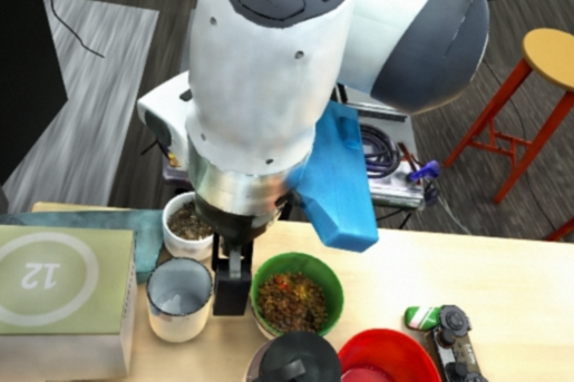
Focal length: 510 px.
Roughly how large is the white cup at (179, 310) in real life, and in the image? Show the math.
Physical size ~ 10.6 cm
Edges: (179, 257), (179, 341)
Size in pixels = 341 - 257 = 84 px
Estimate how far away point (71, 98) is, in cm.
208.0
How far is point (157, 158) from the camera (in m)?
1.995
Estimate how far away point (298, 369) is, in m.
0.437
